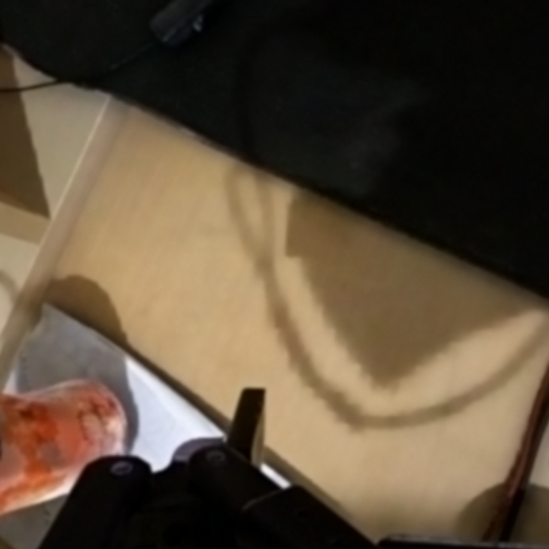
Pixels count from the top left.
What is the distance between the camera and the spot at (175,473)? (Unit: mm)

113

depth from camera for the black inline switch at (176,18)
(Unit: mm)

332

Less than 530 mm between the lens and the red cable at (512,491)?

yes

